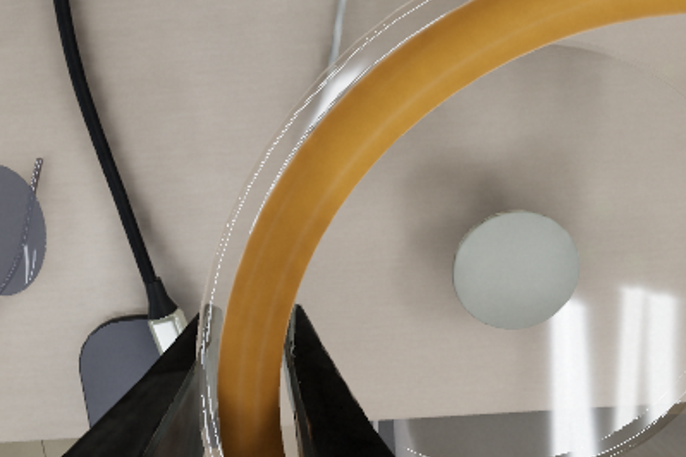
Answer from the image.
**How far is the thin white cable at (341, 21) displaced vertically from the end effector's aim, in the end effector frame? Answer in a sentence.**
Offset is 55 mm up.

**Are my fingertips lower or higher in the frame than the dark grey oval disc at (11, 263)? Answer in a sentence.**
In the frame, the fingertips appear lower than the dark grey oval disc at (11, 263).

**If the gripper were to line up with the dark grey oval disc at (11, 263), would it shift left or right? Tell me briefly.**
Left, that's it.

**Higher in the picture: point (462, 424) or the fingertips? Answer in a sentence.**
The fingertips are higher in the picture.

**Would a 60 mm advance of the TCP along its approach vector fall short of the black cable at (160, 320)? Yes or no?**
no

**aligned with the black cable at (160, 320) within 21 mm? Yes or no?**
no

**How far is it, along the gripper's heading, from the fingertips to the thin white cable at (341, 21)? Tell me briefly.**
70 mm from the fingertips.

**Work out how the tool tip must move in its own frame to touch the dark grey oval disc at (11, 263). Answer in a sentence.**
It's 87 mm left, 21 mm down and 49 mm forward.

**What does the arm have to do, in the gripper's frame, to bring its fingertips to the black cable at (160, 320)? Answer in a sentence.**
The fingertips will meet the black cable at (160, 320) after a gripper-frame move of 35 mm left, 35 mm down and 36 mm forward.

